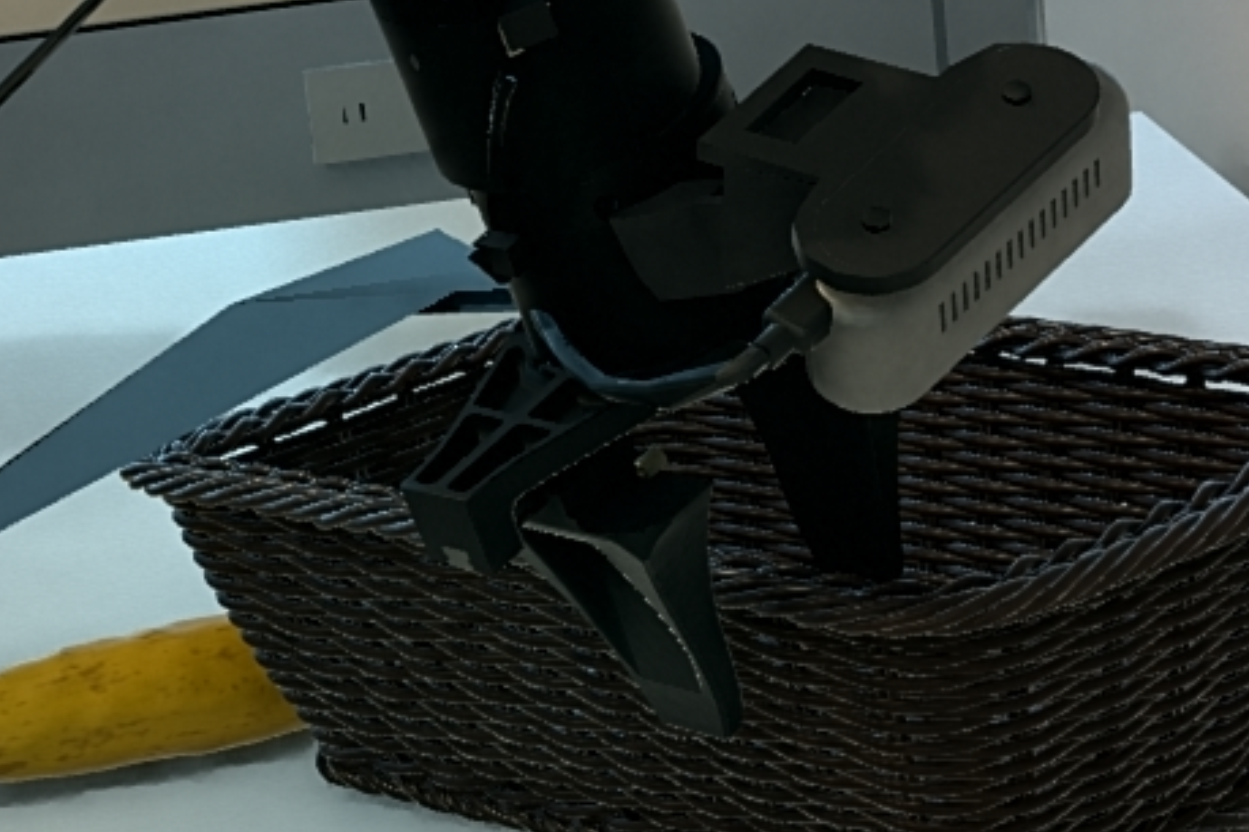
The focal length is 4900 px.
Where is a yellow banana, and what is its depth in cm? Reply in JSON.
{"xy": [104, 689], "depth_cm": 126.0}
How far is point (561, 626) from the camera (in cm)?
112.5
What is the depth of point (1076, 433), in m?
1.222
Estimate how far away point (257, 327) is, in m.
1.083
